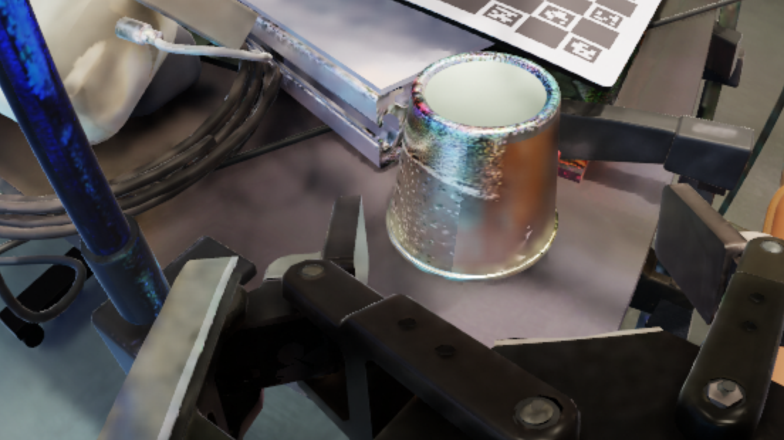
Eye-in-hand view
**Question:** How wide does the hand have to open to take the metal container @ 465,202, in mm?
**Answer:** 61 millimetres.

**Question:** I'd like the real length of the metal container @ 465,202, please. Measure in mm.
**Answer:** 90 millimetres.

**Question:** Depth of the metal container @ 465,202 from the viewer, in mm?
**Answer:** 221 millimetres.

